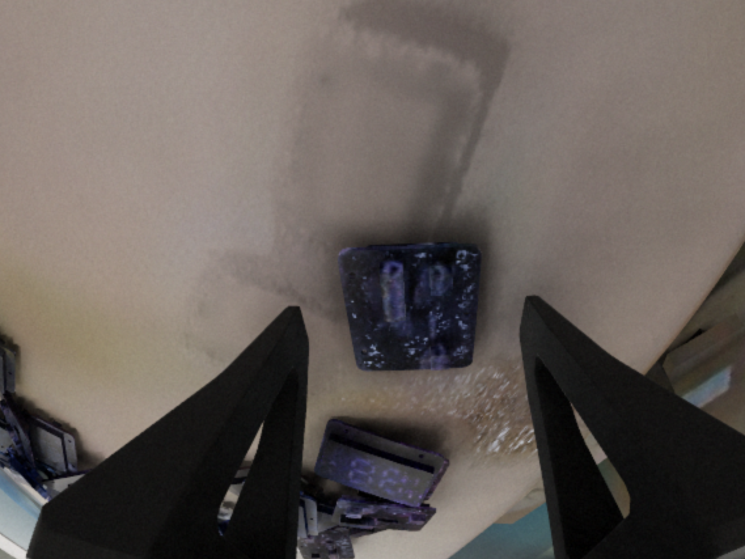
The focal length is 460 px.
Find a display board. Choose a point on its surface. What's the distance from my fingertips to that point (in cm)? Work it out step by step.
Where the fingertips would meet: at (413, 320), depth ≈ 11.0 cm
Display board: at (431, 296), depth ≈ 11.0 cm
Forward = object depth - fingertip depth = 11.0 - 11.0 = 0.0 cm
Right of the fingertips ≈ 0.4 cm
Down from the fingertips ≈ -0.6 cm
Distance = √(forward² + right² + down²) = √(0.0² + 0.4² + (-0.6)²) = 0.7 cm
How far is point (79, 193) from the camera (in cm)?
9.7
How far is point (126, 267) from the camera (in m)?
0.111
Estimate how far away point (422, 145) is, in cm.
9.4
